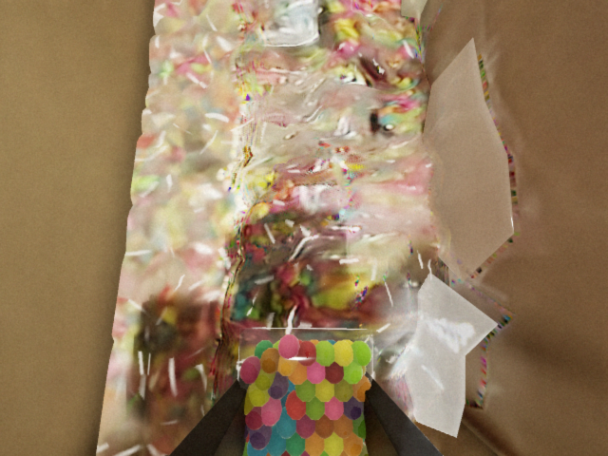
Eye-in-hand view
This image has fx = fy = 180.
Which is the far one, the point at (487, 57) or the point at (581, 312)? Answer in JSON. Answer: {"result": "point at (487, 57)"}
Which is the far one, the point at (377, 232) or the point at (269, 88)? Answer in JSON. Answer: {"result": "point at (269, 88)"}
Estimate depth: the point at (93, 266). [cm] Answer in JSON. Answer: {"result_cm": 11.8}
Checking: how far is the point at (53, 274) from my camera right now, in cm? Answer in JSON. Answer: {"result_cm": 10.0}
